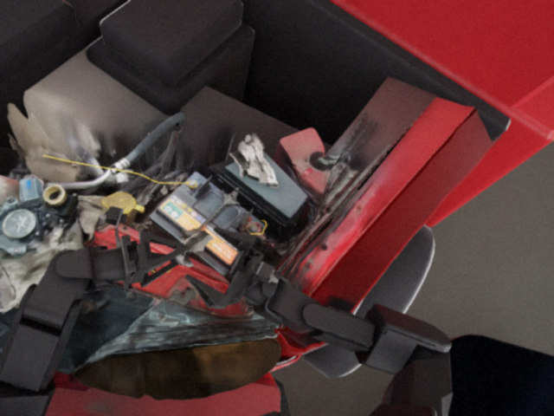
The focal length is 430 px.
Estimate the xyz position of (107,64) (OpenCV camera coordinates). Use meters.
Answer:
(-0.492, -0.416, 1.252)

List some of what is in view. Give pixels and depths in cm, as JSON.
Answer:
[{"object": "yellow washer cap", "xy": [121, 194], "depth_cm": 96.0}, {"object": "window regulator", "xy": [45, 208], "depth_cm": 89.1}, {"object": "white dirty rag", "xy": [255, 164], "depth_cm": 106.2}, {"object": "hose", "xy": [159, 130], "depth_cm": 115.7}]

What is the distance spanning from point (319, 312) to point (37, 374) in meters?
0.471

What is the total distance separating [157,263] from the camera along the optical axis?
70.1cm

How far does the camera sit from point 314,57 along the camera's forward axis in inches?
56.04

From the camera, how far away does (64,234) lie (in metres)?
0.920

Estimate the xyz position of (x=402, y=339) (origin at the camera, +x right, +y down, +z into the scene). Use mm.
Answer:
(236, 248, 814)

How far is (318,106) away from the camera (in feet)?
5.202

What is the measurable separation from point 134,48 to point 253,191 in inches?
20.71

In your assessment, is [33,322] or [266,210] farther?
[266,210]

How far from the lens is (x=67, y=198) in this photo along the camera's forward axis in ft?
2.992

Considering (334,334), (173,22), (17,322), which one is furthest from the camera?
(173,22)

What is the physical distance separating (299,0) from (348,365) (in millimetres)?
1166

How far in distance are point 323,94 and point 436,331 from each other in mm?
933

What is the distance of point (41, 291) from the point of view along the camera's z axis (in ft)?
2.111

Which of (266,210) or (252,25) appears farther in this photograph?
(252,25)

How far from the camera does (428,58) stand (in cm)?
126.1

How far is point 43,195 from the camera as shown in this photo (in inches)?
34.77
